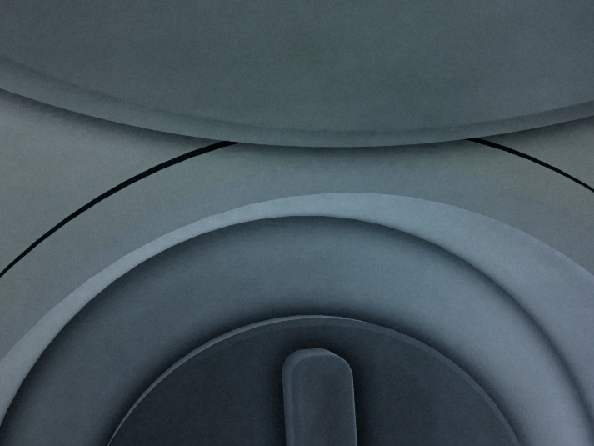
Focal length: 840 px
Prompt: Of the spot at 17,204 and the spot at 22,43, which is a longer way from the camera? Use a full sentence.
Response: Depth comparison of the spot at 17,204 and the spot at 22,43: the farther is the spot at 17,204.

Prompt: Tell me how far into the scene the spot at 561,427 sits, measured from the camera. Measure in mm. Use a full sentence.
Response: The image puts the spot at 561,427 at a depth of 132 mm.

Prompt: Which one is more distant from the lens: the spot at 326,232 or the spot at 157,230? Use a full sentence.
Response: Given the spot at 326,232 and the spot at 157,230, the farther one from the lens is the spot at 326,232.

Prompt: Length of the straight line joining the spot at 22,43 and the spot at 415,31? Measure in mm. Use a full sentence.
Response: The estimated distance from the spot at 415,31 to the spot at 22,43 is 32 mm.

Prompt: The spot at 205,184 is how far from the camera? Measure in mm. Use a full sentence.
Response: The z-distance from the camera to the spot at 205,184 is 90 mm.

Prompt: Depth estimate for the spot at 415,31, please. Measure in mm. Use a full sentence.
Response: The spot at 415,31 is at a depth of 69 mm.

